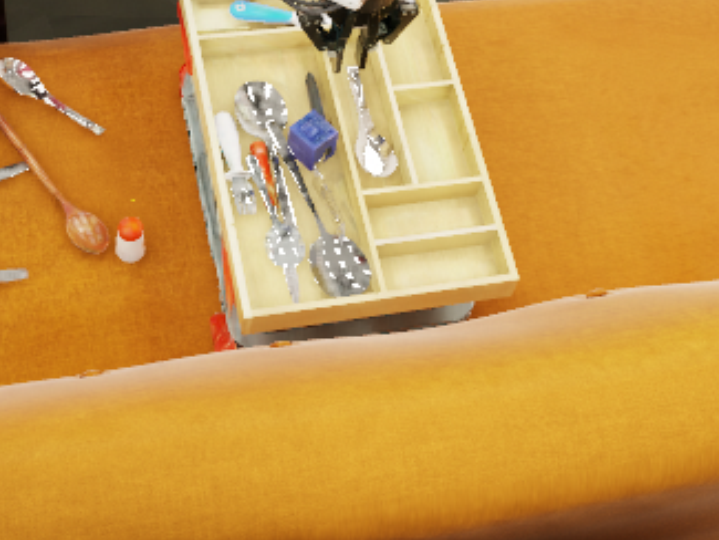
Input: Report the point-to-point distance between the small round spoon @ (290, 251) and the silver soup spoon @ (386, 162).
Output: 0.17 m
Input: Report the point-to-point distance between the point at (304, 142) and the point at (164, 142).
Output: 0.24 m
Input: Report the point-to-point distance between the point at (266, 530) and the point at (160, 346).
Output: 0.54 m
Input: Report the point-to-point distance between the point at (397, 412) and the point at (248, 277).
Output: 0.43 m
Input: Which one is closer up, the small round spoon @ (290, 251) or the point at (673, 479)?
Output: the point at (673, 479)
Input: From this vantage point, how far off is the silver soup spoon @ (386, 162)?
Output: 1.61 m
